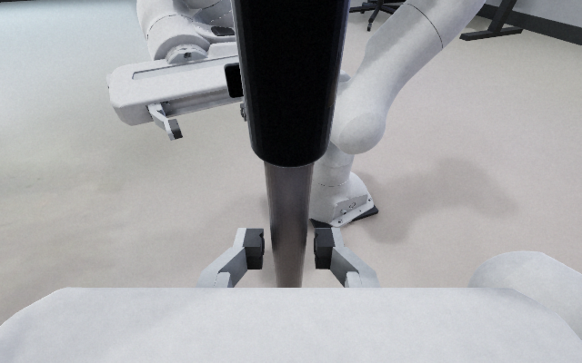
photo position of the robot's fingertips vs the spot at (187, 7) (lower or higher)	lower
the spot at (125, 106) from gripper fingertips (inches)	10
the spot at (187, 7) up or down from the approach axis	up
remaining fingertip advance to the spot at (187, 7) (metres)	0.33
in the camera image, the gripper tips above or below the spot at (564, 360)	above
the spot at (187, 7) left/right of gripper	left
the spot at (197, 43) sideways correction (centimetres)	left 12
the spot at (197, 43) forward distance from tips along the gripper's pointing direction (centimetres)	27
